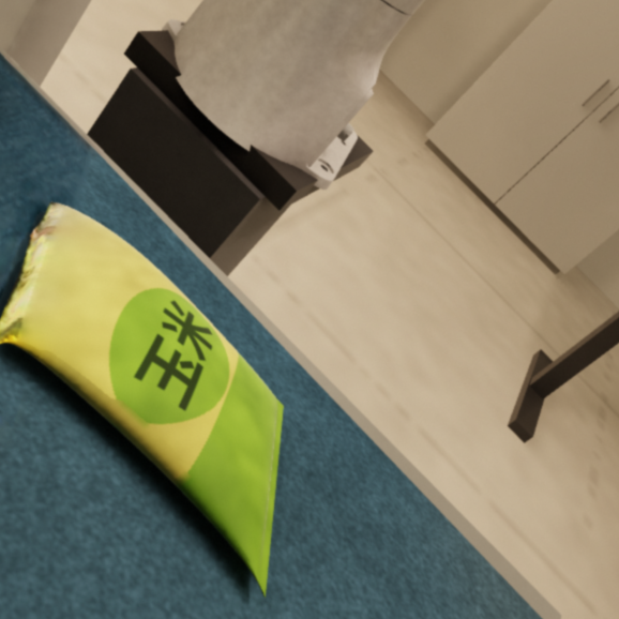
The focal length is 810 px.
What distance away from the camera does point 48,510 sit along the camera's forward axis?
11.94 inches

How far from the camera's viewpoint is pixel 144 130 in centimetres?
61.7

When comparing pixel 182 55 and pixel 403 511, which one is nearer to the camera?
pixel 403 511

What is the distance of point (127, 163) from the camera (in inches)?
24.86

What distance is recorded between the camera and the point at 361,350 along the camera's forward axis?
82.74 inches

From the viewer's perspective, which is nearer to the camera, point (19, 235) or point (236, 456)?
point (236, 456)

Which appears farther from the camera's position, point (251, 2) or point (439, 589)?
point (251, 2)

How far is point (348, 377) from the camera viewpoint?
1971mm

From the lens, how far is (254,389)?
1.302 feet

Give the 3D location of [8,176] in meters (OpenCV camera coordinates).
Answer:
(-0.159, -0.070, 0.420)

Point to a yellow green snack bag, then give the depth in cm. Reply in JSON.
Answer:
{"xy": [129, 345], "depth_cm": 34.8}

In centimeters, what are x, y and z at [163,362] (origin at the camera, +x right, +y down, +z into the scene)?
(-6.4, 2.3, 35.3)

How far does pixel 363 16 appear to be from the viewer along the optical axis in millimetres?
562

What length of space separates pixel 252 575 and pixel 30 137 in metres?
0.275

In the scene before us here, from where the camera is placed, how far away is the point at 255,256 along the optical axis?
6.772 ft

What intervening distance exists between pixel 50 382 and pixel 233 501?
0.310 feet

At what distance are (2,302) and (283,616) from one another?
186 mm

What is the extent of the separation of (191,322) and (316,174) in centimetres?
28.1
